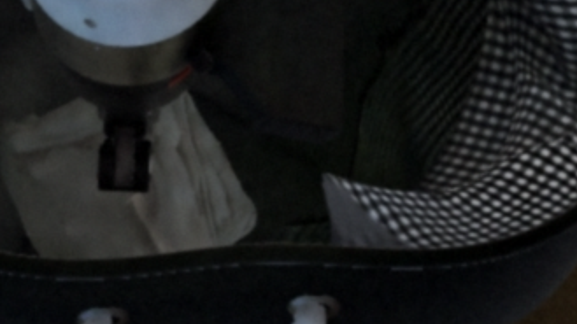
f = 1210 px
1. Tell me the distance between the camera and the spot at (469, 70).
That's 74.6 centimeters.
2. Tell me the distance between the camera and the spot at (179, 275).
That's 50.3 centimeters.
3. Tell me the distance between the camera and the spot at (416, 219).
That's 53.6 centimeters.
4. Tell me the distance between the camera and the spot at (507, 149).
That's 59.0 centimeters.
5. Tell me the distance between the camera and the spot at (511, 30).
That's 62.5 centimeters.
